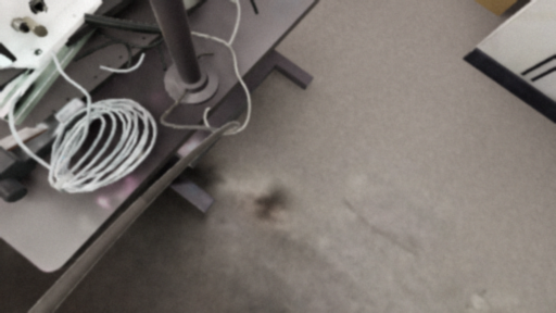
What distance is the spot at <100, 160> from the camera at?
353 mm
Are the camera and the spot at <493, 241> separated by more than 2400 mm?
No
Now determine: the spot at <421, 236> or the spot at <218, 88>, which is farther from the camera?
The spot at <421, 236>
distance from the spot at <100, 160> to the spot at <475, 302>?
1552 mm
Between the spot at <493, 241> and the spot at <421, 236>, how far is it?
401 mm
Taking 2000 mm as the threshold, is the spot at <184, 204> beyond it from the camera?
No
